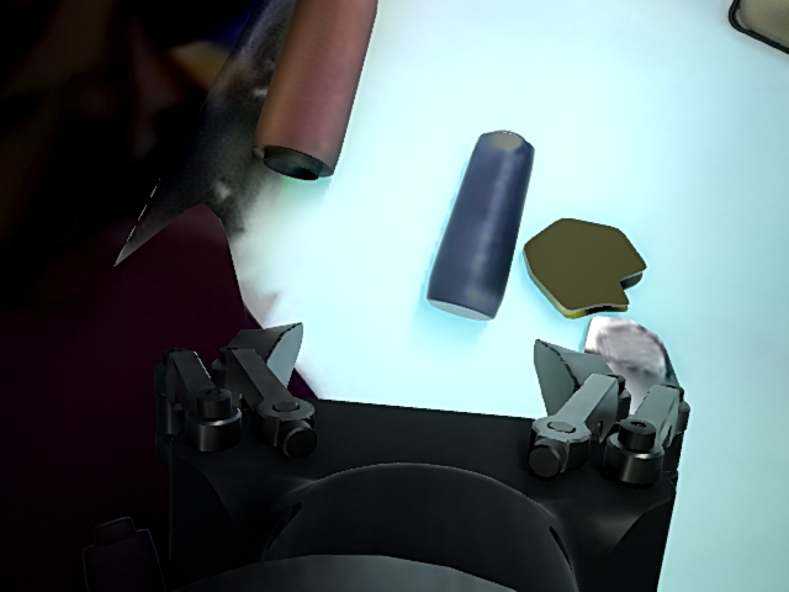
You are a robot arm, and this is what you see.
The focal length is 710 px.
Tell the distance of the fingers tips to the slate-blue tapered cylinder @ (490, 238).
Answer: I estimate 15.4 centimetres.
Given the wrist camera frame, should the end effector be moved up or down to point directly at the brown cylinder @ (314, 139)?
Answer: Move the hand up.
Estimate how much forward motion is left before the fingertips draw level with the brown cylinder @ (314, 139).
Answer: 15.5 centimetres in the pointing direction.
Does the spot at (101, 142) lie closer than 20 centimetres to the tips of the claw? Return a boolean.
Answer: false
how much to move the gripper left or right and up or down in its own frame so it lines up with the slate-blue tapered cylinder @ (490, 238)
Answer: The sideways and vertical offset from the gripper's axis to the slate-blue tapered cylinder @ (490, 238) is 3.9 centimetres right and 1.0 centimetres up.
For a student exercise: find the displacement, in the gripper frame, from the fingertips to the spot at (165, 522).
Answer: 13.3 centimetres left, 13.4 centimetres down and 9.6 centimetres forward in the gripper frame.
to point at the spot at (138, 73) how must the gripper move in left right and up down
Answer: Go 16.9 centimetres left and 10.0 centimetres up.
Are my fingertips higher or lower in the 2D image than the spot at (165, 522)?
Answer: The fingertips are higher in the 2D image.
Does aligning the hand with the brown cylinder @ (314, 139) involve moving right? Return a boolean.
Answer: false
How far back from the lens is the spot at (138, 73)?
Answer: It's about 42.2 centimetres away.
